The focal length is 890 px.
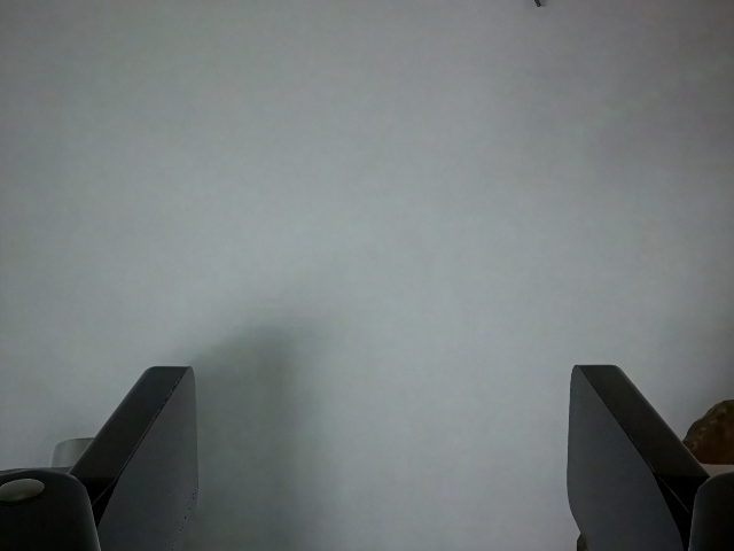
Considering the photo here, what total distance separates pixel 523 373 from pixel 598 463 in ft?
0.381

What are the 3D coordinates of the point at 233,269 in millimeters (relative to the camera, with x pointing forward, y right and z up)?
(217, -33, 2)

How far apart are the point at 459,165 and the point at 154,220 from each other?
8.4 cm

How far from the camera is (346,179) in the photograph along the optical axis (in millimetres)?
235

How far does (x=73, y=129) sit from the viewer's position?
221 millimetres

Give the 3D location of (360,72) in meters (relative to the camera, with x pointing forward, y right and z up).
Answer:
(0.249, -0.002, 0.057)

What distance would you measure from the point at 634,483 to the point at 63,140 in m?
0.170

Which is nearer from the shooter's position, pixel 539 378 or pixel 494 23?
pixel 539 378

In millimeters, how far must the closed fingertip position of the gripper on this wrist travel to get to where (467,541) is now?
88

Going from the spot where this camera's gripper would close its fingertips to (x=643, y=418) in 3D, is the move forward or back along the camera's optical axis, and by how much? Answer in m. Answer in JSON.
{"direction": "back", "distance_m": 0.028}

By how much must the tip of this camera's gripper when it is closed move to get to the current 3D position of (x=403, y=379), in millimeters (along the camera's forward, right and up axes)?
(87, 7, -4)

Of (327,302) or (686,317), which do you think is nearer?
(327,302)

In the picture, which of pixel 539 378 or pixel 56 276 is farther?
pixel 539 378

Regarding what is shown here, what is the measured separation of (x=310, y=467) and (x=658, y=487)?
12.6cm

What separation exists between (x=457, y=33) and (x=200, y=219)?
0.099 m

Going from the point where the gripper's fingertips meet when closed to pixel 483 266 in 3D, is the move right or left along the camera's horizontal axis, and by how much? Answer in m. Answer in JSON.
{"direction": "right", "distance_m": 0.029}

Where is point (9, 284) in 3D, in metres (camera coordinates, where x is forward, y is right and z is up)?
(0.202, -0.082, -0.002)

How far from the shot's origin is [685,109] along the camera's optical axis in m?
0.274

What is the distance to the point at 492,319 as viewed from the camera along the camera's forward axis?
23.0 centimetres

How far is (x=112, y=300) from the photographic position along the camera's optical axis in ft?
0.679

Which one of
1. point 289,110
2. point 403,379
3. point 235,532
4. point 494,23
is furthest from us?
point 494,23

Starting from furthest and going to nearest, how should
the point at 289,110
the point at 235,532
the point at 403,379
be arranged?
the point at 289,110 > the point at 403,379 > the point at 235,532

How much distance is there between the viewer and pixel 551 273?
0.240 meters

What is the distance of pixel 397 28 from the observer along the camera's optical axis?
0.846ft

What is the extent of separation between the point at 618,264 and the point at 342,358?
0.280ft

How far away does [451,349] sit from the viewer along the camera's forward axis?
22.4 cm

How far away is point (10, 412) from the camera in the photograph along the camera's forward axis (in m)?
0.192
